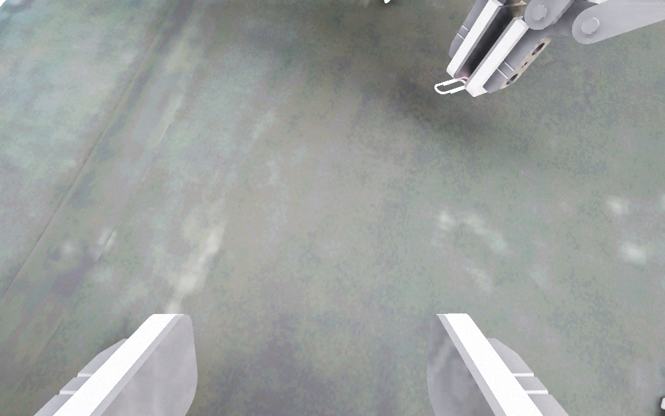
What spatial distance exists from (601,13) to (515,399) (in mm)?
135

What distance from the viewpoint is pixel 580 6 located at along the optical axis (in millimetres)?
126

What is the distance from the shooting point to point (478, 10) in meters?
0.154

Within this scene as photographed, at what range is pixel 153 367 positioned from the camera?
6.1 cm

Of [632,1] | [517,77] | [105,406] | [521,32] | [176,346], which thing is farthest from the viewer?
[517,77]

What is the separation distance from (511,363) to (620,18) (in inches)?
4.87

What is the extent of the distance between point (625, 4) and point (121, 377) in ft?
0.563

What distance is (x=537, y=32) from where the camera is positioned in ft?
0.459

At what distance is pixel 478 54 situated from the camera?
0.167m

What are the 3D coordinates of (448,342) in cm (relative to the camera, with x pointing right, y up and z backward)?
(2.2, -2.6, -6.6)

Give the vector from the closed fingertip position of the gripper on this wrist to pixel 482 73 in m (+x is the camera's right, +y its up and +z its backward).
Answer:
(0.075, 0.096, -0.084)

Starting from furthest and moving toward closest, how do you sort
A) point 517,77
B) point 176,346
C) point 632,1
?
point 517,77 → point 632,1 → point 176,346

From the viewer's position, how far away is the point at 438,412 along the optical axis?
2.86 inches

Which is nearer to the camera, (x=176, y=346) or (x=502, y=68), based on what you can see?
(x=176, y=346)

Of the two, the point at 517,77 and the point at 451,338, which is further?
the point at 517,77

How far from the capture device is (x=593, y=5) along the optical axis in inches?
4.85

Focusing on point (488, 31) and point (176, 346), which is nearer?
point (176, 346)

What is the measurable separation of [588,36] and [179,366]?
16.5 centimetres

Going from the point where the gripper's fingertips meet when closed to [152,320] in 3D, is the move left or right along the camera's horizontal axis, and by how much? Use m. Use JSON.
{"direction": "left", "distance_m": 0.032}

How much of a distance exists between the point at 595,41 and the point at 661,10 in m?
0.018

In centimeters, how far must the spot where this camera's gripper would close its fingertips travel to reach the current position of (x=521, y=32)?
14.9

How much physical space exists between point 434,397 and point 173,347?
0.056 m

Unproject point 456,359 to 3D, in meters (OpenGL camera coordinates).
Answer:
(0.022, -0.027, -0.062)

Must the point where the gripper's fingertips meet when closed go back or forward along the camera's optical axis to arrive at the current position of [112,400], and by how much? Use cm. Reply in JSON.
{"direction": "back", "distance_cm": 2.6}

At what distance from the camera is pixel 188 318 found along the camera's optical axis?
0.075 m

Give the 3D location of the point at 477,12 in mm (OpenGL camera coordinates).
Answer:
(66, 89, -155)

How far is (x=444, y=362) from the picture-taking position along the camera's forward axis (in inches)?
2.69
